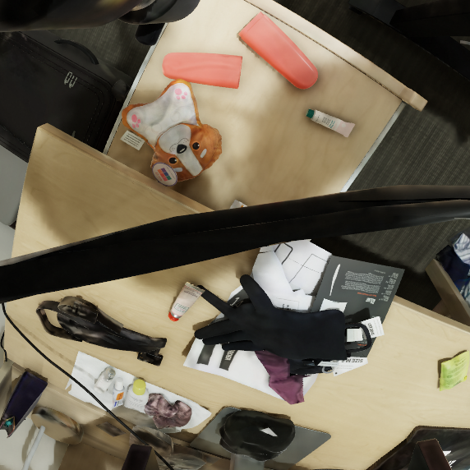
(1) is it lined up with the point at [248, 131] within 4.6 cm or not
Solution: no
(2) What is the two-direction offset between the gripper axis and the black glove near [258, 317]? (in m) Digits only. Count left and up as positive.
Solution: +0.022, -0.154
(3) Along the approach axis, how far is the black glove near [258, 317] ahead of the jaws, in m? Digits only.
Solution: 0.376
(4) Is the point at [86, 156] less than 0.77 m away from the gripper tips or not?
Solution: yes
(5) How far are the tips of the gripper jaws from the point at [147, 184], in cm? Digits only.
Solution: 41.0
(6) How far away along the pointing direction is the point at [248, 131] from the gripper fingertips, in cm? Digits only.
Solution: 42.9
